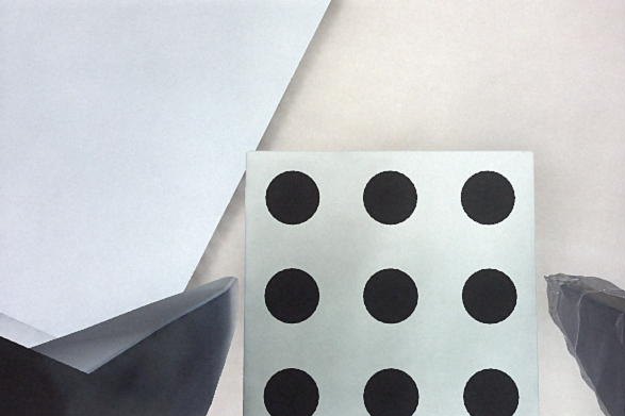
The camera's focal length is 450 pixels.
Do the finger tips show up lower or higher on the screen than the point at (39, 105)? lower
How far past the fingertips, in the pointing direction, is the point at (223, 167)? 3.8 centimeters
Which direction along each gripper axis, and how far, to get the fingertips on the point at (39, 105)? left by 10.8 centimeters; up by 4.4 centimeters; forward by 4.4 centimeters
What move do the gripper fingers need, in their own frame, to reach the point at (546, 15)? right by 5.4 centimeters; up by 7.2 centimeters; forward by 5.9 centimeters
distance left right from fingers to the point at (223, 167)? left by 5.0 centimeters
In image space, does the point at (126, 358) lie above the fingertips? no
